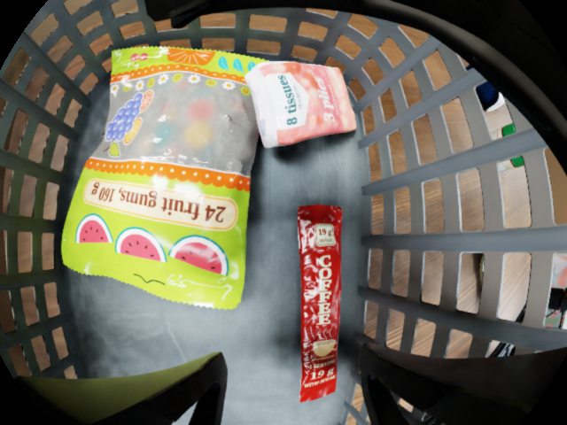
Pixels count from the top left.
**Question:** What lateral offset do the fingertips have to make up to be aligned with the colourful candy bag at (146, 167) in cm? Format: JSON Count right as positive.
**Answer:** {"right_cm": -8.0}

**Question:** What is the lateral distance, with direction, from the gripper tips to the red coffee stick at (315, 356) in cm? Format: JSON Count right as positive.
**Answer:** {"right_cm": 2.0}

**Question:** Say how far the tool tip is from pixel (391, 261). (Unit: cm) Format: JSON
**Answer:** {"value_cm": 8.2}

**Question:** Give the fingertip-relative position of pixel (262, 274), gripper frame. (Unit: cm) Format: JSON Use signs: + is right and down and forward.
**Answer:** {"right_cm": -1.7, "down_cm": -2.3, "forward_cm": 7.0}

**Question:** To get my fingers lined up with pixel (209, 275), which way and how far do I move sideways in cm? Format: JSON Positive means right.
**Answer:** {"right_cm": -4.6}

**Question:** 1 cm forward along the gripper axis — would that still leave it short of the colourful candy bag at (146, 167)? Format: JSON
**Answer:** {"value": true}

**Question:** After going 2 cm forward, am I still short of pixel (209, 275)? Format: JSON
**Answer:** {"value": true}

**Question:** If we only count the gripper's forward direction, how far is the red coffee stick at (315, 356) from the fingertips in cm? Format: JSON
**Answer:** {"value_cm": 5.7}

